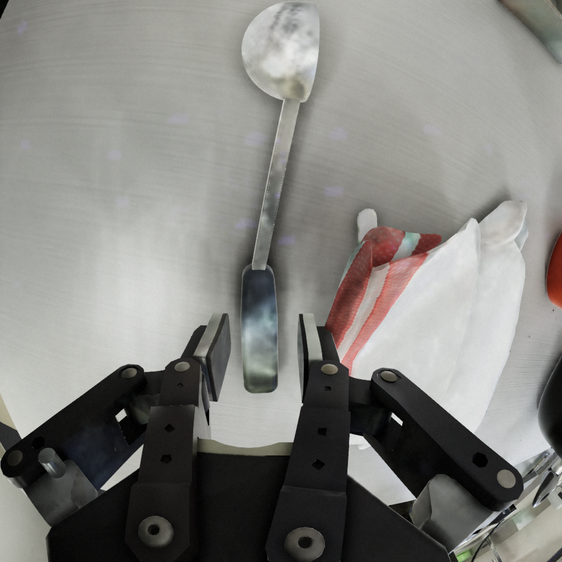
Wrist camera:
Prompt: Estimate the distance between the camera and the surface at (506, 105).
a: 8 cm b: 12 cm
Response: b

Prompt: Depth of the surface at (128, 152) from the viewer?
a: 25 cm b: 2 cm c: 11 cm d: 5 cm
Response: c

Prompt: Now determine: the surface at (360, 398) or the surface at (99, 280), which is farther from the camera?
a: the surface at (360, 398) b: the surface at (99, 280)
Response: b

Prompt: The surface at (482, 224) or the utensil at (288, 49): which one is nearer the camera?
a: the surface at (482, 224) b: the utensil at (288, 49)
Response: b

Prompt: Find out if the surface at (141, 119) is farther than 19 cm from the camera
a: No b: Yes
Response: a

